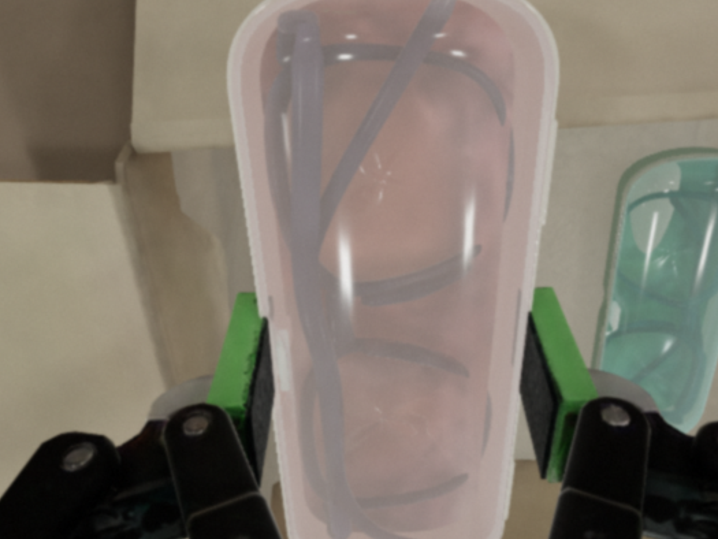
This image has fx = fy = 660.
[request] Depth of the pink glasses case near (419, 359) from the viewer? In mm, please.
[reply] 132 mm.
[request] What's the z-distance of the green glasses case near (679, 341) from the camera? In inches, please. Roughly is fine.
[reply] 12 in.
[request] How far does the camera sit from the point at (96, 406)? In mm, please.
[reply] 250 mm.
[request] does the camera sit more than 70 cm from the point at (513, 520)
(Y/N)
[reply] N.
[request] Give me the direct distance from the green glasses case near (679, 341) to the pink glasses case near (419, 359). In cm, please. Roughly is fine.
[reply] 22 cm.
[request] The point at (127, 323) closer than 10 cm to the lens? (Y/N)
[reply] N.
